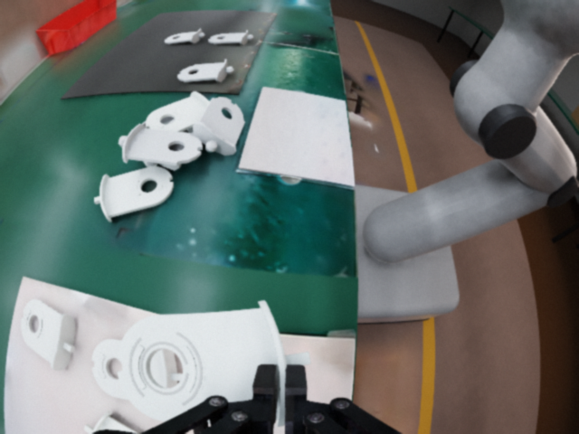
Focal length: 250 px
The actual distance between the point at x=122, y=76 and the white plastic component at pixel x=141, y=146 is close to 0.279 m.
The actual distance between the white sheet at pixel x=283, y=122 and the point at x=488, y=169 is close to 0.506 m.
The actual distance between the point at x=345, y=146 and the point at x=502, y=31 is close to 0.307 m.
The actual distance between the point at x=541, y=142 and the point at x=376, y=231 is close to 0.463 m.
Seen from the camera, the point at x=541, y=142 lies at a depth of 0.262 m.
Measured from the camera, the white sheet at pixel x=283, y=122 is 0.326 m away.
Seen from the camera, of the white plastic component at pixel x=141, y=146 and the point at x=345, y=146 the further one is the point at x=345, y=146.
